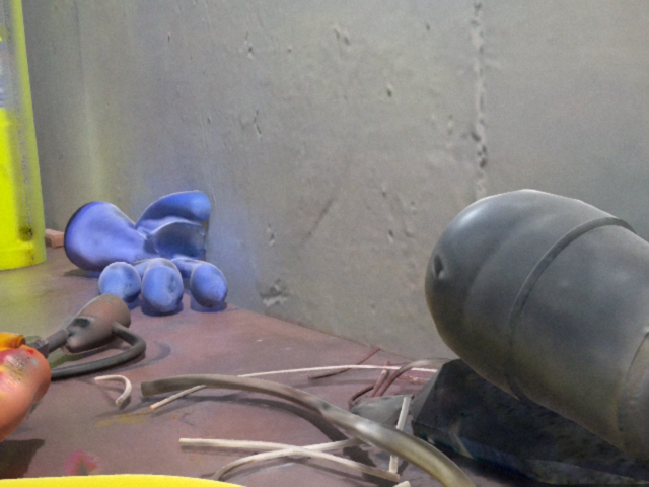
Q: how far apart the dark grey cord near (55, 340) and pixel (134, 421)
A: Approx. 10.1 centimeters.
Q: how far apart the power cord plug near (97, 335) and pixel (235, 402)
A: Approx. 11.8 centimeters.
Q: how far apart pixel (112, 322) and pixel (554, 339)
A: Approx. 27.0 centimeters.
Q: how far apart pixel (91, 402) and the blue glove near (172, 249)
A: Approx. 24.0 centimeters.
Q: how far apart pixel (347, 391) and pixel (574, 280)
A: Approx. 13.9 centimeters.
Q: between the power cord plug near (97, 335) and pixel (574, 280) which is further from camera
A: The power cord plug near (97, 335).
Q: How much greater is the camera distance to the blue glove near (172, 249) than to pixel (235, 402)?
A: Approx. 24.3 centimeters.
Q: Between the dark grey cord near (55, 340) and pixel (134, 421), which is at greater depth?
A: The dark grey cord near (55, 340).
